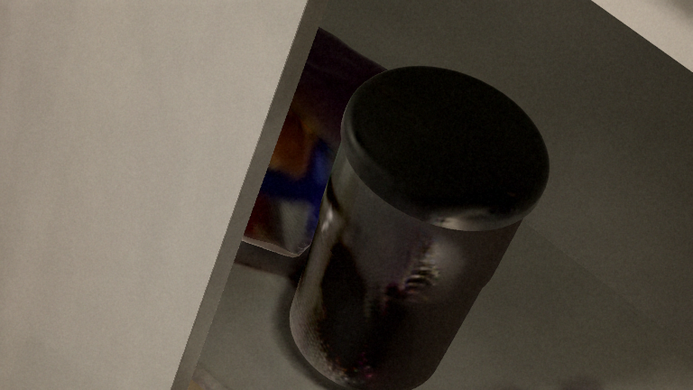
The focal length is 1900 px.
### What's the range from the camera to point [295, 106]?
I'd say 920 mm.

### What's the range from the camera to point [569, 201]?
I'd say 1045 mm.

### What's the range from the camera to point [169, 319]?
I'd say 809 mm.

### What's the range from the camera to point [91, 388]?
I'd say 870 mm.

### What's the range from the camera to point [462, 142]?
I'd say 837 mm.

